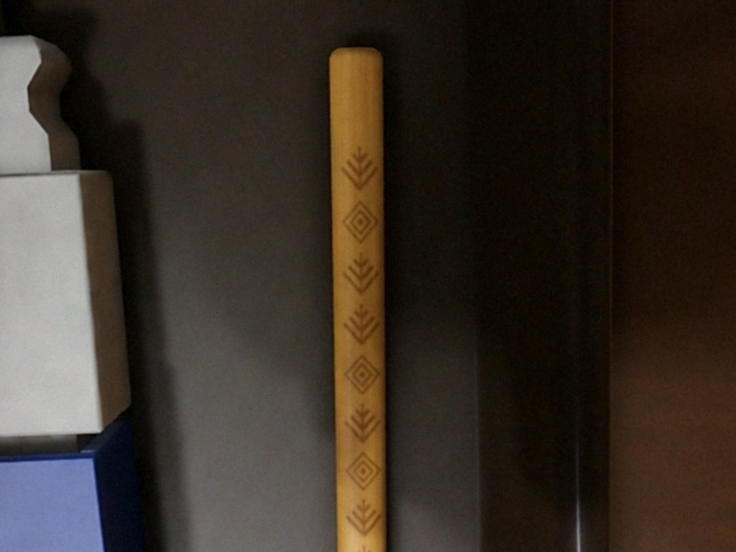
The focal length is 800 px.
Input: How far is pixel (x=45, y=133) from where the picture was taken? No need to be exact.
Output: Around 0.10 m
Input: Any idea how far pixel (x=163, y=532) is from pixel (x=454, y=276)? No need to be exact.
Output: Around 0.06 m
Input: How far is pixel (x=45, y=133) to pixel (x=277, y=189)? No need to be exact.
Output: Around 0.03 m
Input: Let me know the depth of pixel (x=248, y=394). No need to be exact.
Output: Around 0.12 m
